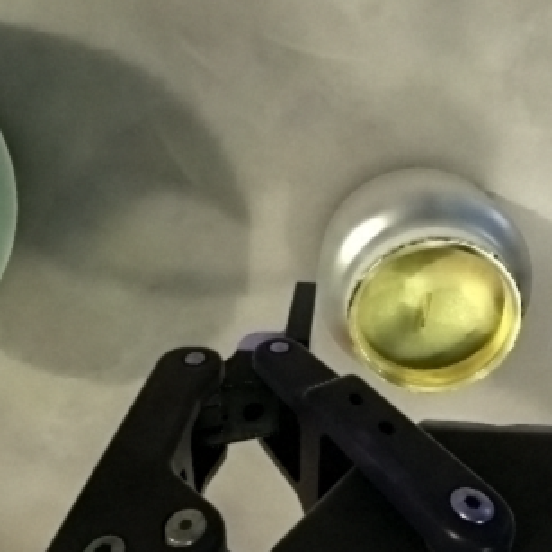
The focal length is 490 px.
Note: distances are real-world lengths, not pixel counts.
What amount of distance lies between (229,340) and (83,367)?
0.08 m

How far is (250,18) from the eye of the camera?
0.19 metres

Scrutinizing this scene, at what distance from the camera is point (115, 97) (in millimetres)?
207

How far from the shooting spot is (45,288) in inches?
9.70

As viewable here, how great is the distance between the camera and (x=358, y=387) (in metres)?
0.09

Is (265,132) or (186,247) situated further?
(186,247)

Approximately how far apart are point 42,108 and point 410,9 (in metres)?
0.15

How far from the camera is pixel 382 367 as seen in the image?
171 millimetres

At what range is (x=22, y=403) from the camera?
27.6cm

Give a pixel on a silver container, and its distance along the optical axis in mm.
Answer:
(428, 277), 167 mm

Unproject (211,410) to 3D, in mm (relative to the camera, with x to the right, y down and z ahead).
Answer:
(-13, 30, 112)

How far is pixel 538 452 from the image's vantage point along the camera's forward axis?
84 mm

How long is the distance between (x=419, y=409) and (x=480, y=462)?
0.560 feet

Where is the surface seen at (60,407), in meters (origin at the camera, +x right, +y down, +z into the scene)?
(-0.109, 0.068, 0.274)

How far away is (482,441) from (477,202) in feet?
0.32

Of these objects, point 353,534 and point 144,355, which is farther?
point 144,355

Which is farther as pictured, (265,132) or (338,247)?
(265,132)

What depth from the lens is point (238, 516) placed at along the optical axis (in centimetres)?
29.0
